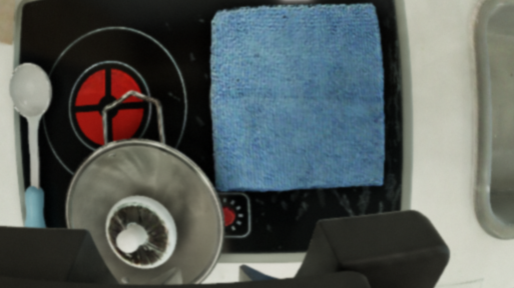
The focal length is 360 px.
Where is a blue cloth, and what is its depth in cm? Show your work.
Location: (276, 134)
Edges: (294, 5), (301, 188)
Size in the image = sqrt((301 - 294)^2 + (188 - 5)^2) = 183 px
True size: about 10.9 cm
Distance = focal length * true size / size in the image = 360 * 10.9 / 183 = 21.4 cm
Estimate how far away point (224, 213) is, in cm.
21.8
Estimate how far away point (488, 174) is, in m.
0.197
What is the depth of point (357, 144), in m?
0.202
